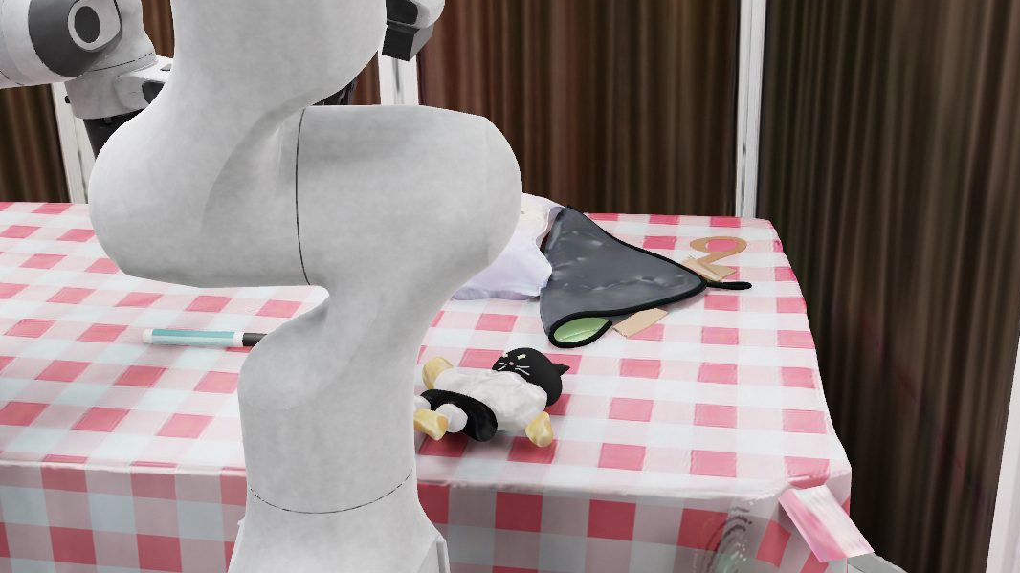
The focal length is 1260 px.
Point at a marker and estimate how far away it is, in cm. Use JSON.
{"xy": [232, 336], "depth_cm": 130.7}
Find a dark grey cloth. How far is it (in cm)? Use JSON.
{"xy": [635, 284], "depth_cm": 144.0}
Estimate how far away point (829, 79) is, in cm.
179.6
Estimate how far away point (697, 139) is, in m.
1.936
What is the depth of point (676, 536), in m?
1.100
